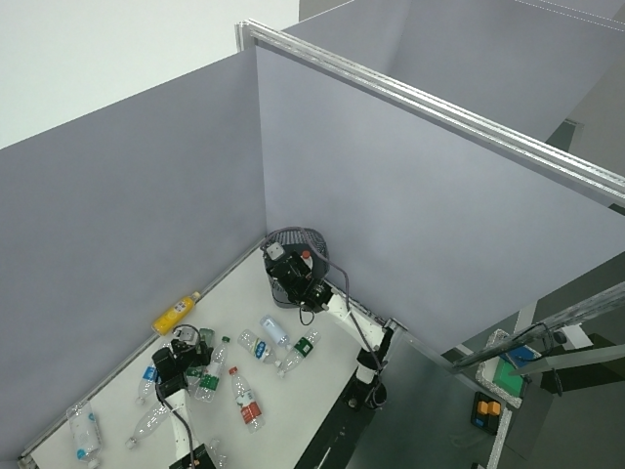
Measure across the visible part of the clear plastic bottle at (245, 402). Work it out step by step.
Physical span ≈ 21.7 cm
Edges: (232, 371), (258, 430)
Span in the image = √((258 - 232)² + (430 - 371)²) = 64 px
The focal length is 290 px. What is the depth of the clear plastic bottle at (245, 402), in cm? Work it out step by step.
Depth = focal length × physical span / span in the image = 290 × 21.7 / 64 = 98.3 cm
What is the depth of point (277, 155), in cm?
108.5
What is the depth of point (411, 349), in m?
1.242
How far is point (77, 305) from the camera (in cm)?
81.7
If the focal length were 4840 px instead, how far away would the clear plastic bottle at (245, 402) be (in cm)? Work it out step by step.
Depth = focal length × physical span / span in the image = 4840 × 21.7 / 64 = 1641.1 cm
